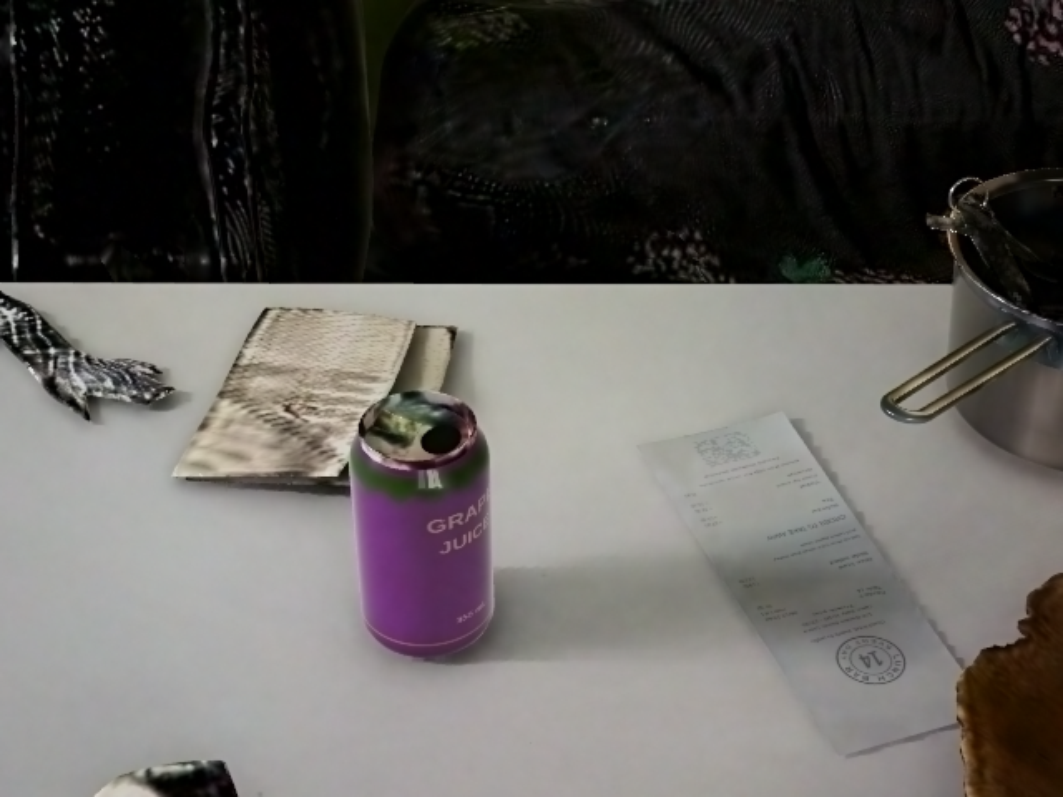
the purple soda can length	130 millimetres
farther from viewpoint the metal utensil vs the white paper receipt	The metal utensil
the purple soda can est. width	65 millimetres
measured distance the white paper receipt seen at (904, 688) to the purple soda can seen at (422, 457)	257 millimetres
